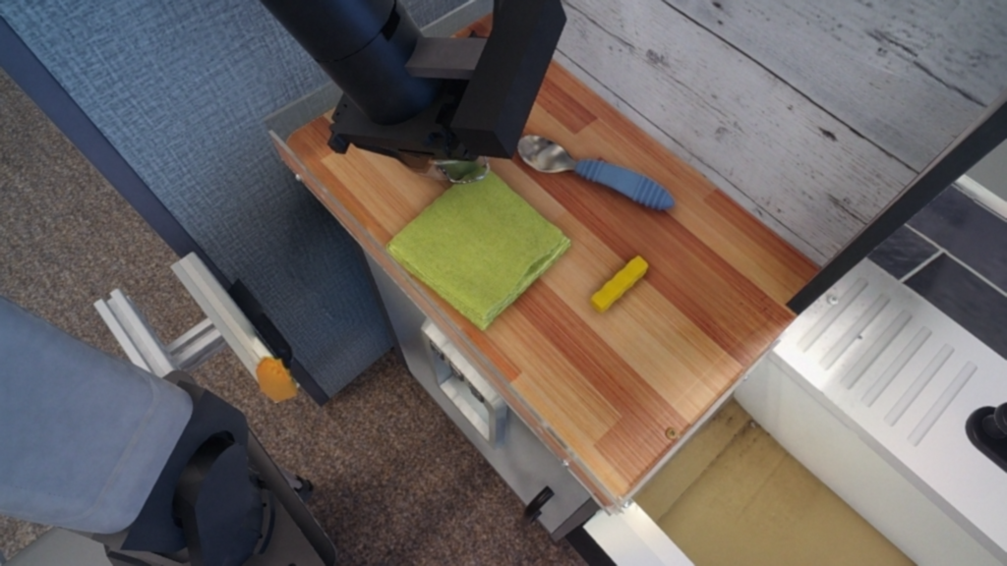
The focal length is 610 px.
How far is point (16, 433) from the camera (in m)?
0.172
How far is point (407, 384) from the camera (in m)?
0.958
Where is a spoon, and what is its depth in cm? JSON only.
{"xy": [654, 198], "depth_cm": 47.6}
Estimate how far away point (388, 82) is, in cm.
33.2
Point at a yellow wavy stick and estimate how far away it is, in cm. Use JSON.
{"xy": [623, 278], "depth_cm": 44.5}
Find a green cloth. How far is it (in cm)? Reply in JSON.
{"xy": [501, 230], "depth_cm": 46.5}
